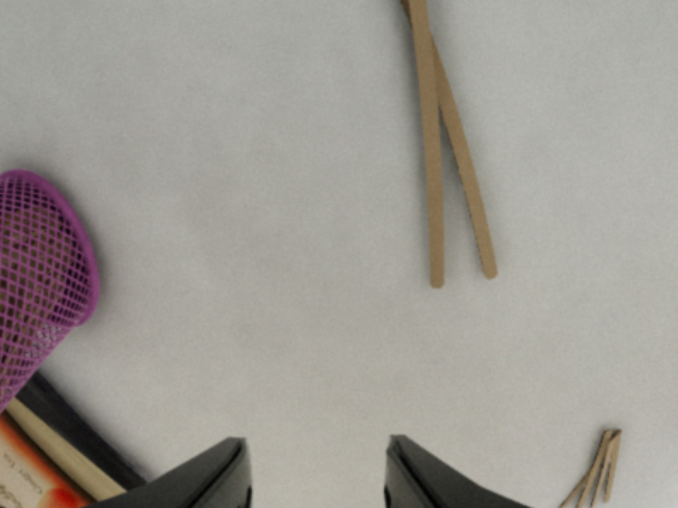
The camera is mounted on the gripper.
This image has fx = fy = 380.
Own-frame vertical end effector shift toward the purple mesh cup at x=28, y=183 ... up
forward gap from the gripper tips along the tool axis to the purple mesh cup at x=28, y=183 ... 5.7 centimetres
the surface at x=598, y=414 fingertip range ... 16.1 centimetres
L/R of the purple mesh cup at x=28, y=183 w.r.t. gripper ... left
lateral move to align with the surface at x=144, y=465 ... 12.1 centimetres left
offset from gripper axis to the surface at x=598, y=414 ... 13.9 centimetres right; 4.7 centimetres down
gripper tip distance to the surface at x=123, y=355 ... 12.9 centimetres
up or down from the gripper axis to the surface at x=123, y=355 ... down
